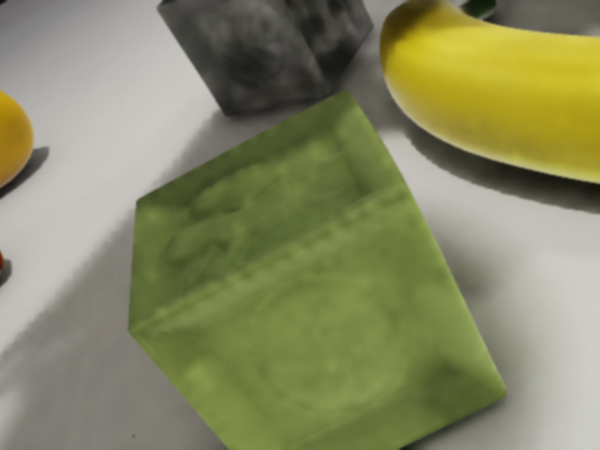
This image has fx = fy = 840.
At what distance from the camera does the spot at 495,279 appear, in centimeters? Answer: roughly 19.6 cm
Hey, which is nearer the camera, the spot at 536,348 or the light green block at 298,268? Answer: the light green block at 298,268
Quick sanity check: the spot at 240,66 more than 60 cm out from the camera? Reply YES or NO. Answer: NO
